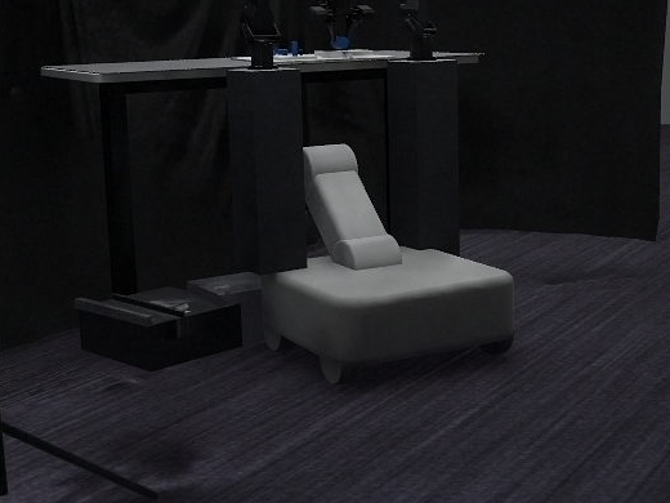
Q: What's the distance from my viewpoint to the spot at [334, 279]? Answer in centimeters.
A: 302 cm
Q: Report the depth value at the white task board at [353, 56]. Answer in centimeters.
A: 356 cm
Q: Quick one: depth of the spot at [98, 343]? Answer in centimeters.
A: 322 cm
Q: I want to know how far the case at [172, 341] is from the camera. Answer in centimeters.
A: 310 cm
